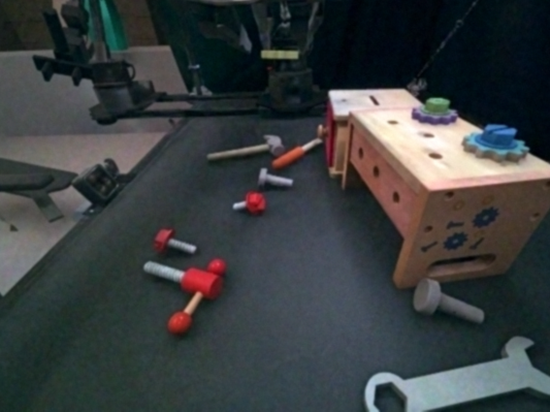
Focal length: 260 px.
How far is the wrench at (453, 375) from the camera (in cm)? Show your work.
Real size: about 13.7 cm
Endpoints: (367, 384), (536, 368)
Size in pixels = sqrt((536 - 367)^2 + (384 - 368)^2) = 170 px
Distance = focal length * real size / size in pixels = 260 * 13.7 / 170 = 21.0 cm
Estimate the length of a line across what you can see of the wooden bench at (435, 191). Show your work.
Real size: about 20.0 cm
Endpoints: (393, 276), (470, 124)
Size in pixels = sqrt((470 - 393)^2 + (276 - 124)^2) = 170 px
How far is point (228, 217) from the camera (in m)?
0.391
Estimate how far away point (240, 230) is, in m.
0.366
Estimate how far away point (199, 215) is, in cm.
39.7
